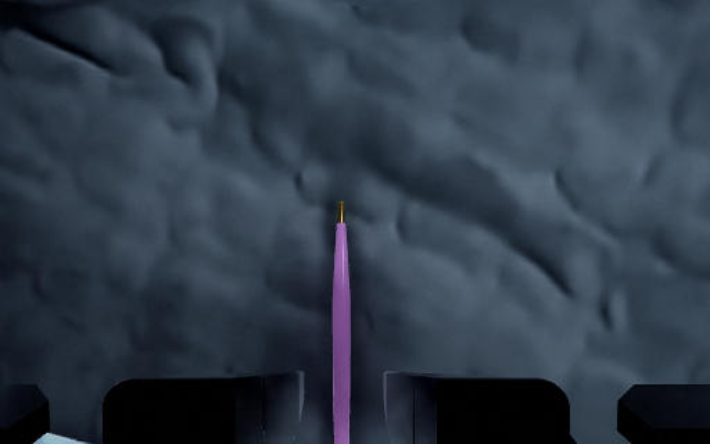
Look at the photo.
From where the picture was taken, the point at (430, 189) is about 19.8 centimeters away.
From the look of it, the point at (11, 146) is 19.7 centimeters from the camera.
The pink applicator pen seen at (339, 310) has a depth from the camera of 19.0 centimeters.
The camera is separated from the point at (305, 79) by 19.7 centimeters.
Looking through the camera, the point at (513, 144) is about 19.6 centimeters away.
The camera is separated from the point at (160, 124) by 19.7 centimeters.
The depth at the point at (463, 93) is 19.7 centimeters.
